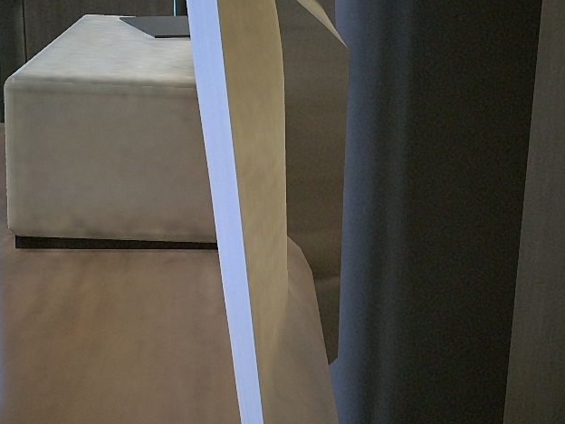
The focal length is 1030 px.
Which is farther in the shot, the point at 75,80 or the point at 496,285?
the point at 75,80

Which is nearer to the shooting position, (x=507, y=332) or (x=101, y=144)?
(x=507, y=332)

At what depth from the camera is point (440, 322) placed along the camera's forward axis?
305 millimetres

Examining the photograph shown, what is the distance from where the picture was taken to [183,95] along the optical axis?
0.264 meters

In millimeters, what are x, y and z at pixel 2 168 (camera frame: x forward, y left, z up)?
(356, 96, 15)

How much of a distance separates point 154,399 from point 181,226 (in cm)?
8.4

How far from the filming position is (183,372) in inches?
8.21

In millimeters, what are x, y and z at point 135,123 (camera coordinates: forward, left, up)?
(266, 38, 23)

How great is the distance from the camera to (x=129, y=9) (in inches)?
62.36

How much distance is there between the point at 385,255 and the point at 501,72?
18.4 cm

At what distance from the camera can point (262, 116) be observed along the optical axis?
176 mm

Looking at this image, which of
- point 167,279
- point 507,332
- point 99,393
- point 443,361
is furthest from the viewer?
point 443,361

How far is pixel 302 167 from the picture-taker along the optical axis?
26.7 cm

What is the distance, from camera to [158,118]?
0.872 ft

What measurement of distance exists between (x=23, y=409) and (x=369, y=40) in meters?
0.307

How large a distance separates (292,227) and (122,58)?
74mm

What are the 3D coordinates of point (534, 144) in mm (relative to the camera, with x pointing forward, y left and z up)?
(1644, -402, 108)

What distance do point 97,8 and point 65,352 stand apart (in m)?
1.429

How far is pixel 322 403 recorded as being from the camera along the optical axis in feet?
0.626

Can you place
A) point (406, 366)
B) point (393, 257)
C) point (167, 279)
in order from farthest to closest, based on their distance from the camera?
point (393, 257), point (406, 366), point (167, 279)

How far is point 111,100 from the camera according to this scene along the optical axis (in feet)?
0.866

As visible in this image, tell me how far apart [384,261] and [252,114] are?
0.836 feet
